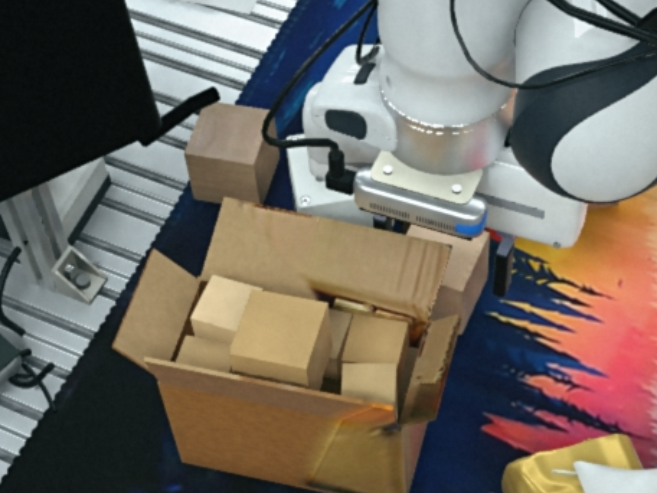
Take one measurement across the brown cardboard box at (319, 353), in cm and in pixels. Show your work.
Real size ≈ 21.9 cm
Endpoints: (125, 312), (445, 380)
Size in the image = √((445 - 125)² + (380 - 312)²) = 327 px
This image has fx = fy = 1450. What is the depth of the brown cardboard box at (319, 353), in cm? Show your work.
Distance = focal length · real size / size in the image = 1450 · 21.9 / 327 = 97.1 cm
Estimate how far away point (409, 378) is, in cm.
100.0
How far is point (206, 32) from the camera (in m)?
1.314
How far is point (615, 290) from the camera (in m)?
1.127
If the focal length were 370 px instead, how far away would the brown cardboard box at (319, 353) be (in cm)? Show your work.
Distance = focal length · real size / size in the image = 370 · 21.9 / 327 = 24.8 cm
